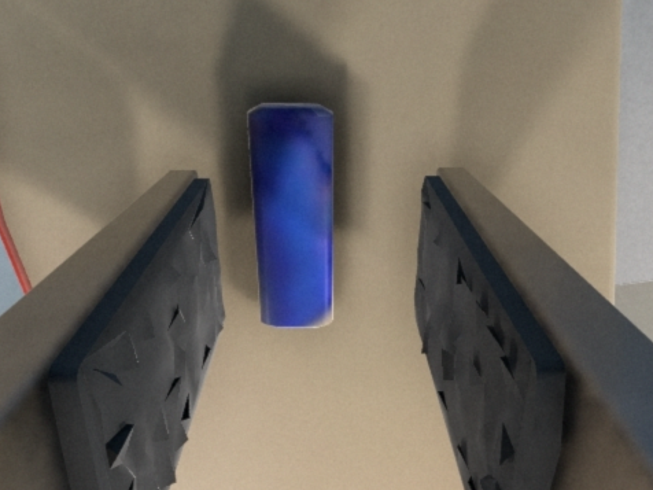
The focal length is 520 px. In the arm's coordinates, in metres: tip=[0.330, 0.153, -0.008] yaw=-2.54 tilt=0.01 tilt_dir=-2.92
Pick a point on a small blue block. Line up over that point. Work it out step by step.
Small blue block: at (286, 239)
Spot straight below the gripper: (318, 235)
Offset right in the image ≈ -0.006 m
Offset up in the image ≈ -0.001 m
Image right, in the arm's axes = (cos(yaw), sin(yaw)) = (cos(-2.54), sin(-2.54)) = (-0.824, -0.566)
Image up, in the arm's axes = (-sin(yaw), cos(yaw)) = (0.566, -0.824)
Move = offset right · image right + offset up · image up = -0.006 · (-0.824, -0.566) + (-0.001) · (0.566, -0.824) = (0.004, 0.004) m
Target = tip + move = (0.330, 0.153) + (0.004, 0.004) = (0.334, 0.157) m
Distance to move = √(0.004² + 0.004²) = 0.006 m
Lined up before the move (within 0.02 m)? 0.006 < 0.02, so yes
